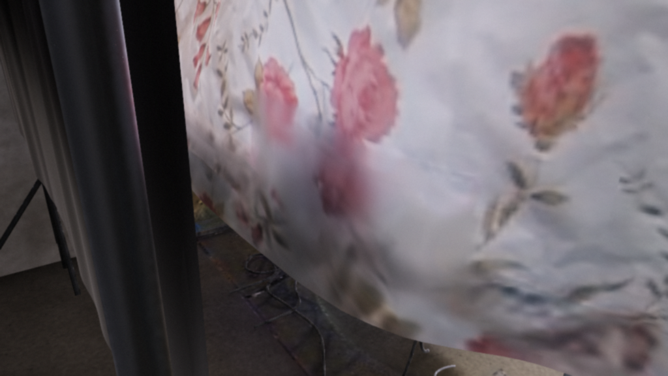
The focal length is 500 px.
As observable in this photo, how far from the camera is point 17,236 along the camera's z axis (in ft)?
5.179

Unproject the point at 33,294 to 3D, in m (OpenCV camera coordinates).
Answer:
(-0.918, 0.326, 1.536)

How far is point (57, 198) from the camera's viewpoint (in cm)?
84.0

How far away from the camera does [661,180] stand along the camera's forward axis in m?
0.219

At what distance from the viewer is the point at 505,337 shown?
0.911ft

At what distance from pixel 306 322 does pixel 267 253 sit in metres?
1.163

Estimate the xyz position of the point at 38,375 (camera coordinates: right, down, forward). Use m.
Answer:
(-0.744, 0.470, 1.263)

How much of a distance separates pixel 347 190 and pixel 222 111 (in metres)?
0.161

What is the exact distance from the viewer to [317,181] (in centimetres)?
30.5

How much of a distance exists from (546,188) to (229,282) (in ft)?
4.895

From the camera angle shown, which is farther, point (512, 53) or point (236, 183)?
point (236, 183)

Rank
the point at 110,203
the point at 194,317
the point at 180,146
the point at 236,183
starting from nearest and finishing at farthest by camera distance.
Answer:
the point at 110,203, the point at 180,146, the point at 194,317, the point at 236,183

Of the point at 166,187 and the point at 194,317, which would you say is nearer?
the point at 166,187

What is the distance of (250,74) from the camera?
357 mm

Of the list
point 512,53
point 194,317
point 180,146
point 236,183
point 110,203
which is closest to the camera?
point 110,203

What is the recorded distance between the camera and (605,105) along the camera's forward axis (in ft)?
0.705

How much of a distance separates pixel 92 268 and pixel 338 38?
0.422 m

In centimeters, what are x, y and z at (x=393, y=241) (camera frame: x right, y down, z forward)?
(3.2, 2.8, 26.8)

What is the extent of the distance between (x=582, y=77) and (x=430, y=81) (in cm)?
6.4

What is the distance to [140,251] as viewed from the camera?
19.0cm

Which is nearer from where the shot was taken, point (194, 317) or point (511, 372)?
point (194, 317)

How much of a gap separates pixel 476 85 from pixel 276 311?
4.521 feet

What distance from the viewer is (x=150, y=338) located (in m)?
0.207
